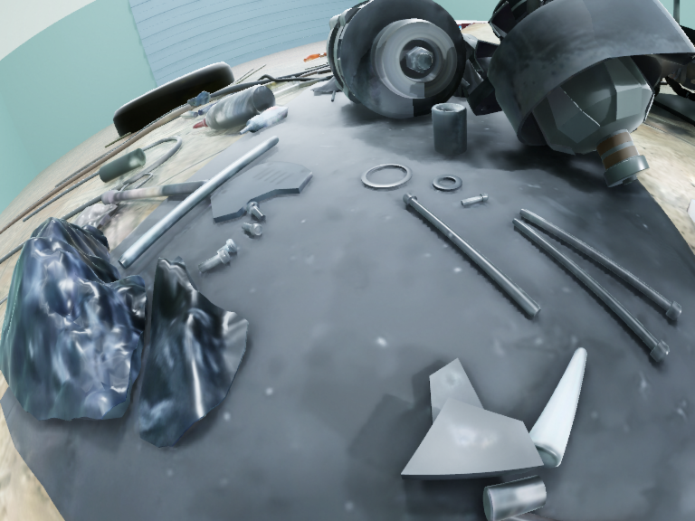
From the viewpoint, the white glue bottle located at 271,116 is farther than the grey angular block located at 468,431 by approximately 291 mm.
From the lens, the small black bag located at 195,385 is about 104 mm away.
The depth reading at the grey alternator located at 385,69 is 237 mm.
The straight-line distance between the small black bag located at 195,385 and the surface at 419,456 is 84 mm.
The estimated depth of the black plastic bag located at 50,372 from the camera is 106 mm.
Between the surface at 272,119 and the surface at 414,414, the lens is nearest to the surface at 414,414.
